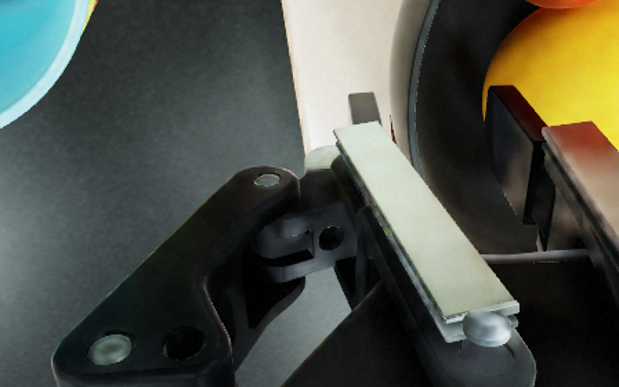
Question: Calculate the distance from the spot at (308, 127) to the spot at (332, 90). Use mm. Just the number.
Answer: 18

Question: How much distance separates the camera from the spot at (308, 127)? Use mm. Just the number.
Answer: 249

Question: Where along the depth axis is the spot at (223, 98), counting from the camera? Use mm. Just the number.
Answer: 279

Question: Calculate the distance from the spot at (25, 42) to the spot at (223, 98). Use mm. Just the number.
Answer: 135

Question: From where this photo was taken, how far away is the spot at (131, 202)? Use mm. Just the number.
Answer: 294

